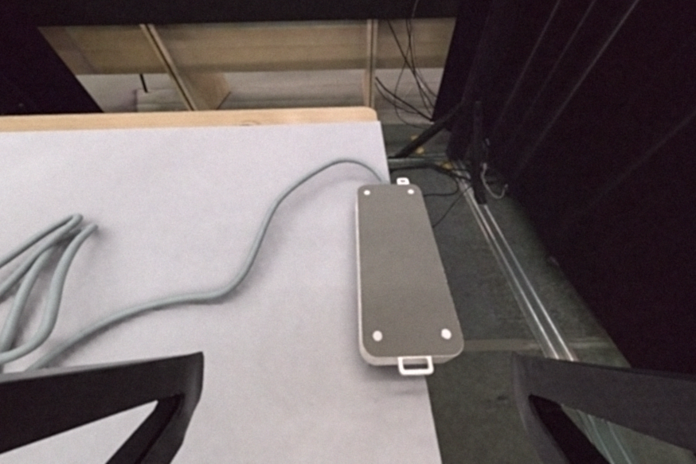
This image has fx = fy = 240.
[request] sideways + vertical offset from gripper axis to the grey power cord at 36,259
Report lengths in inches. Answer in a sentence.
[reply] The alignment correction needed for the grey power cord at 36,259 in the end effector's frame is 11.9 inches left and 0.7 inches up.
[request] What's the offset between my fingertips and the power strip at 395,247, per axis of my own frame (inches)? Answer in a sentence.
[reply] The arm brings its fingertips to the power strip at 395,247 by translating the gripper 1.4 inches right, 1.2 inches up and 5.3 inches forward.
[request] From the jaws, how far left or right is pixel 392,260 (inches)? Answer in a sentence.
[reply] With respect to the gripper tips, the lateral displacement of pixel 392,260 is 1.2 inches right.
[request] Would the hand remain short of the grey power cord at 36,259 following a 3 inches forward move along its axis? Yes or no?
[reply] yes
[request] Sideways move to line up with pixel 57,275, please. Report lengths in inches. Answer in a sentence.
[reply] Lining my fingers up with pixel 57,275 takes a sideways move of 9.4 inches left.
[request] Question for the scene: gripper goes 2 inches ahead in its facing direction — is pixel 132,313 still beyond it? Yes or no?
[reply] yes
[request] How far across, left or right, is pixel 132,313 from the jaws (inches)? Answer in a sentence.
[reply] Seen from the wrist camera, pixel 132,313 is offset from the fingertips by 7.3 inches left.
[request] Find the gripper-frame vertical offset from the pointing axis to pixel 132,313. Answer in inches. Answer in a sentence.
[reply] The TCP, moving up or down in the gripper frame to center on pixel 132,313, needs to go 0.9 inches down.
